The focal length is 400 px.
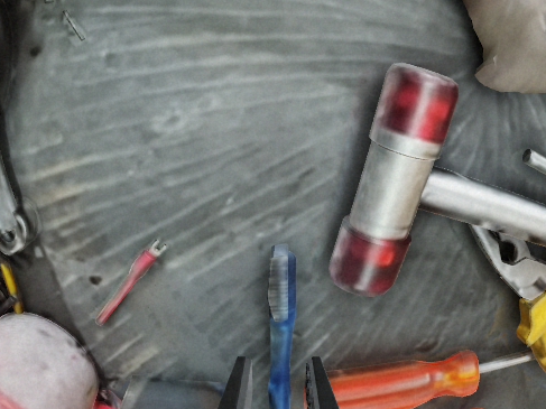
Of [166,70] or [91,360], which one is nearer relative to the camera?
[166,70]

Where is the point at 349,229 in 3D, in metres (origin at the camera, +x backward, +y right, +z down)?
(-0.166, 0.032, 0.010)

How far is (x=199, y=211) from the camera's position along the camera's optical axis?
0.187 meters

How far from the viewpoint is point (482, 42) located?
0.487ft

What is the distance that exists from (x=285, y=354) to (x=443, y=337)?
0.094 m

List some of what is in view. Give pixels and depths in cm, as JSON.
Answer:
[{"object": "orange handled screwdriver", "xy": [377, 393], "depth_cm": 19.7}]

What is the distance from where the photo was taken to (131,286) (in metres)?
0.198

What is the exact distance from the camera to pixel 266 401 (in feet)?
0.754

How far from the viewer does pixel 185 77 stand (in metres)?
0.167

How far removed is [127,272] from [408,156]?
5.88 inches

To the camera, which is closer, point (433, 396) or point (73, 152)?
point (73, 152)

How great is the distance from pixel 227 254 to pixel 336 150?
73mm

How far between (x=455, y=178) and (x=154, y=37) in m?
0.144

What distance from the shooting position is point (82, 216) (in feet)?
0.621

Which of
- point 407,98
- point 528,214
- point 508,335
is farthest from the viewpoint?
point 508,335

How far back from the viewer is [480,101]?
0.543 ft

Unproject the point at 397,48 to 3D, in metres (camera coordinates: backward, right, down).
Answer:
(-0.160, 0.053, -0.069)

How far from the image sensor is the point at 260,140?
176mm
